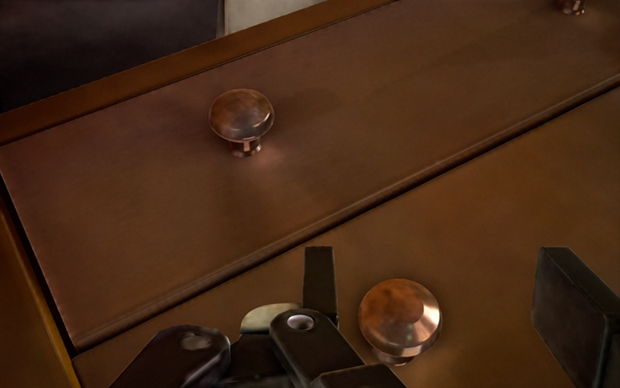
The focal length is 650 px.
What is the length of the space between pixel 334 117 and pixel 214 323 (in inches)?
4.17

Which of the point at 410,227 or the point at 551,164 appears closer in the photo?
the point at 410,227

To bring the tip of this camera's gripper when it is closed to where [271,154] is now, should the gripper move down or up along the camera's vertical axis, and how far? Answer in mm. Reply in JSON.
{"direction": "up", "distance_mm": 36}

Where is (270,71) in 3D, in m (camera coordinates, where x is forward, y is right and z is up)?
(0.295, -0.018, 0.055)

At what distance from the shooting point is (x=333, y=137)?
0.27 meters

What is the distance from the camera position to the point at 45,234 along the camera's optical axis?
235mm

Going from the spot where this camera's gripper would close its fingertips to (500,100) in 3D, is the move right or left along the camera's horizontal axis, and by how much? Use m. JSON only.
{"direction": "right", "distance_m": 0.052}

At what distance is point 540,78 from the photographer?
29.4 cm

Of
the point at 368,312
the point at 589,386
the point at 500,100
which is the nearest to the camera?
the point at 589,386

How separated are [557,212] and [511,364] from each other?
0.07 m

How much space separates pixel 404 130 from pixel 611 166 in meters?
0.08

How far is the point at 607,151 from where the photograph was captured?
0.27 m

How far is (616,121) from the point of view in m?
0.28

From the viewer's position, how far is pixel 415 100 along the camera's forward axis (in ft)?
0.93

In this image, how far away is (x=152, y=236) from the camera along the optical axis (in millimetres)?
235

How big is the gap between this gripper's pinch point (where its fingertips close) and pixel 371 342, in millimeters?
36

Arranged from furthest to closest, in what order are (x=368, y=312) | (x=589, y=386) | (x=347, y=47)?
1. (x=347, y=47)
2. (x=368, y=312)
3. (x=589, y=386)

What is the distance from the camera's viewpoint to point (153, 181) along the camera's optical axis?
252mm

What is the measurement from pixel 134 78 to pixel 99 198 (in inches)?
2.87

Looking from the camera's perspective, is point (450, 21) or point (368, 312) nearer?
point (368, 312)

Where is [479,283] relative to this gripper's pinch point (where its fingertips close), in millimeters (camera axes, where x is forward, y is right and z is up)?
(59, 28, -10)

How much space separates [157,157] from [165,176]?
11mm

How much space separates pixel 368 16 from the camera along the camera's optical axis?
32.3cm

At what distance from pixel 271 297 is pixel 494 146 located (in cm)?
12.0

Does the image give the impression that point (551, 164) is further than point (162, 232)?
Yes

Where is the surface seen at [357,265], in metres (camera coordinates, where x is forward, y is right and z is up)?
(0.230, 0.017, -0.025)

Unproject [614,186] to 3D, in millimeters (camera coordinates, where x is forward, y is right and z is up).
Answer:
(255, 120, 3)
